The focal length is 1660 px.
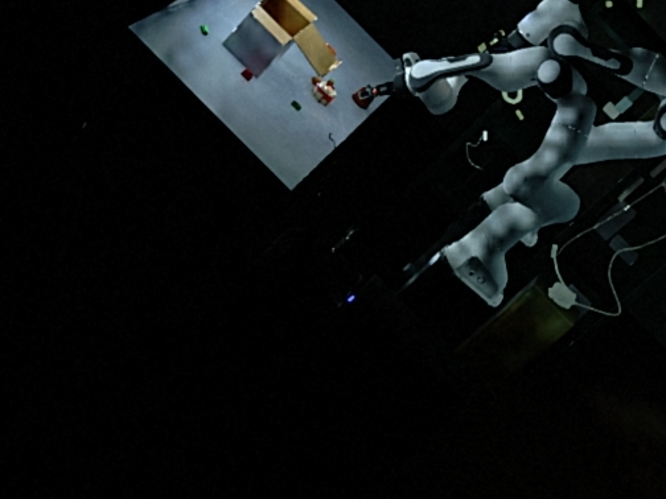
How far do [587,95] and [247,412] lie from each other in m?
1.328

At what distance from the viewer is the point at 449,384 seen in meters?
4.479

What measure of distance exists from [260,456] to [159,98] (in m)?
1.575

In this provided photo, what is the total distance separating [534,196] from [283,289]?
755 mm

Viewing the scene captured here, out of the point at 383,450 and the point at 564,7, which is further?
the point at 564,7

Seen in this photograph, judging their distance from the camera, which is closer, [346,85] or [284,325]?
[284,325]

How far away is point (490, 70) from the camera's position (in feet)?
15.726

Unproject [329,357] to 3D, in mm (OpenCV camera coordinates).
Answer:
(-9, 295, 4543)

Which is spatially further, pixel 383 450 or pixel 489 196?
pixel 489 196

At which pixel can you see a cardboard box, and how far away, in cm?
(270, 20), 467.2 cm

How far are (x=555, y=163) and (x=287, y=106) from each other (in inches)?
30.91

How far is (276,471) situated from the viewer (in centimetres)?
472.9

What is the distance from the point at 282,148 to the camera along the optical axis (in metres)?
4.597

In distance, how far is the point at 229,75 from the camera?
4668 mm

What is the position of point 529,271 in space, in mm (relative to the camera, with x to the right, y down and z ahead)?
(787, 88, 6669)

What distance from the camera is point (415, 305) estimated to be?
15.937ft

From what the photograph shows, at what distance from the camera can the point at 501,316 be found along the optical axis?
5.763 metres

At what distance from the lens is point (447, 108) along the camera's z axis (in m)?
4.920
